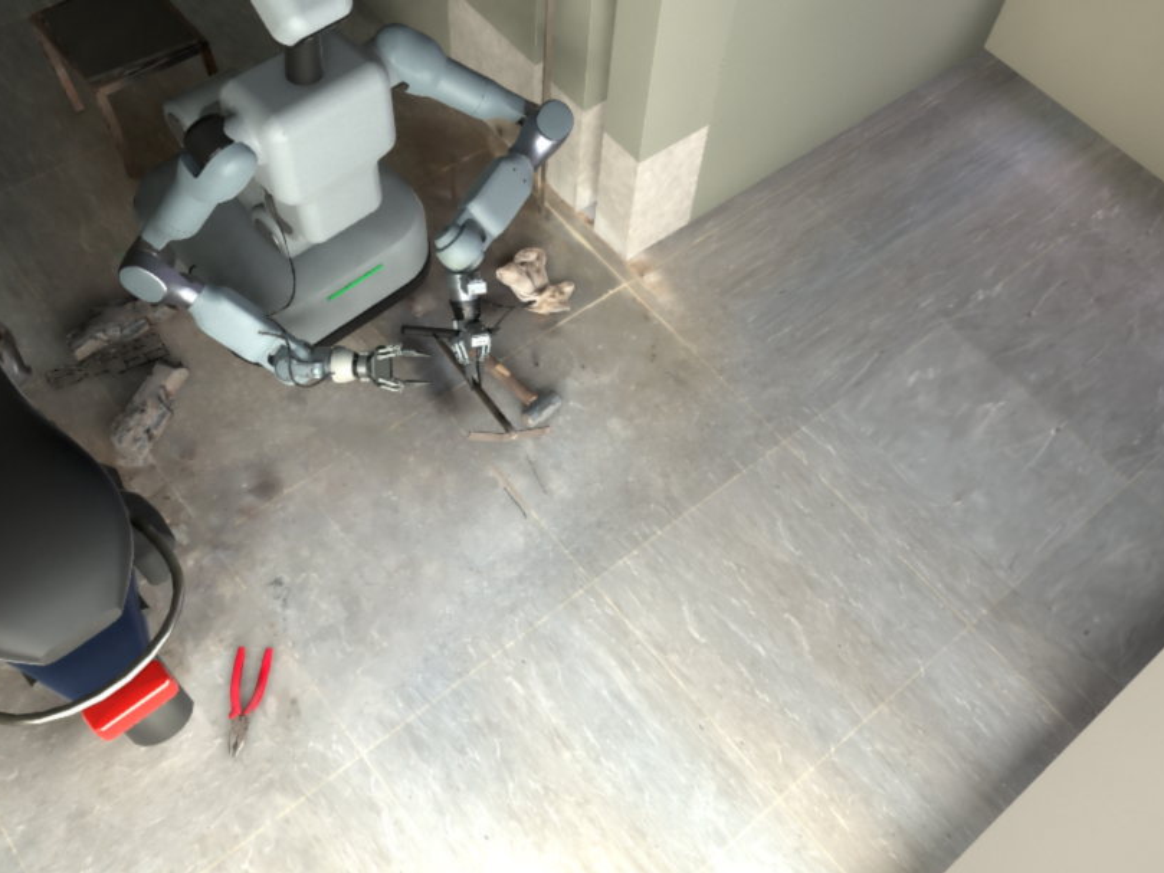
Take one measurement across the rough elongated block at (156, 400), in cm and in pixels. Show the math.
True size ≈ 27.2 cm
Edge pixels: (120, 451), (183, 363)
Apparent size = √((183 − 120)² + (451 − 363)²) = 108 px
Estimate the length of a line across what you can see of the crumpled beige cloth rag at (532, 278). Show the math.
True size ≈ 19.2 cm
Edge pixels: (513, 257), (561, 310)
Apparent size = √((561 − 513)² + (310 − 257)²) = 72 px
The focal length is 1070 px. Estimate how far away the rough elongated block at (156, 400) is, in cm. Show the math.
Depth = focal length × true size ÷ apparent size = 1070 × 27.2 ÷ 108 = 269.5 cm
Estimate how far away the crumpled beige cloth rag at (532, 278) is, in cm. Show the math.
Depth = focal length × true size ÷ apparent size = 1070 × 19.2 ÷ 72 = 285.3 cm
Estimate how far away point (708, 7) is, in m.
2.339
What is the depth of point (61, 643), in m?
1.461
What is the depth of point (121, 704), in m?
1.472
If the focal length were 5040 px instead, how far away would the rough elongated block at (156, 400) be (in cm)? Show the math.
Depth = focal length × true size ÷ apparent size = 5040 × 27.2 ÷ 108 = 1269.3 cm
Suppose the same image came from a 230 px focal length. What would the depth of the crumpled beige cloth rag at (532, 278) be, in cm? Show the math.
Depth = focal length × true size ÷ apparent size = 230 × 19.2 ÷ 72 = 61.3 cm
